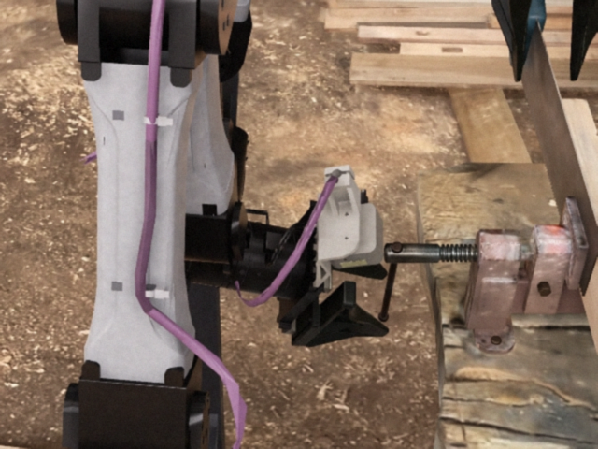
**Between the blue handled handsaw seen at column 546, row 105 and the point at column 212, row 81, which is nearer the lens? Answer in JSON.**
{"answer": "point at column 212, row 81"}

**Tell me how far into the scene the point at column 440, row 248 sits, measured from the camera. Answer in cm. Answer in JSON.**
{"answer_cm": 98.2}

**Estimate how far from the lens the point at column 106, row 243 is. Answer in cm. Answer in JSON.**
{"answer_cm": 73.3}

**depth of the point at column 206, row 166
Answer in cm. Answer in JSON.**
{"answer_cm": 85.4}

